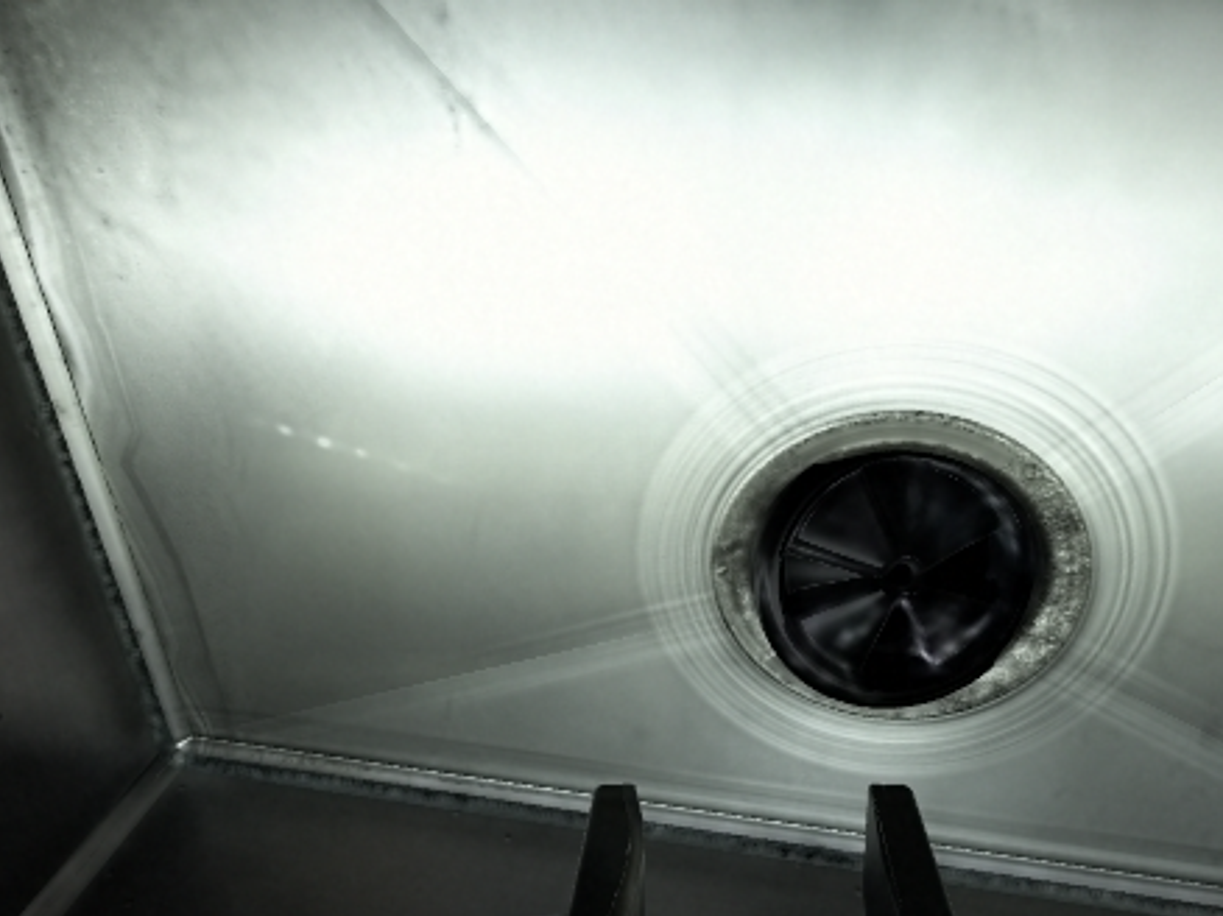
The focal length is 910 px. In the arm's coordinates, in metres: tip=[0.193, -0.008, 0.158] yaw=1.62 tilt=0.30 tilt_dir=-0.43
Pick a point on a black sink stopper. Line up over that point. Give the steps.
Black sink stopper: pixel (959, 548)
Going straight down, the gripper lands at: (803, 438)
Error right in the image ≈ 0.049 m
Error up in the image ≈ -0.037 m
Image right, in the arm's axes = (cos(yaw), sin(yaw)) = (cos(1.62), sin(1.62)) = (-0.049, 0.999)
Image up, in the arm's axes = (-sin(yaw), cos(yaw)) = (-0.999, -0.049)
Move = error right × image right + error up × image up = 0.049 × (-0.049, 0.999) + (-0.037) × (-0.999, -0.049) = (0.035, 0.051) m
Target = tip + move = (0.193, -0.008) + (0.035, 0.051) = (0.228, 0.043) m
Distance to move = √(0.035² + 0.051²) = 0.062 m
Lined up to begin with (within 0.02 m)? 0.062 ≥ 0.02, so no
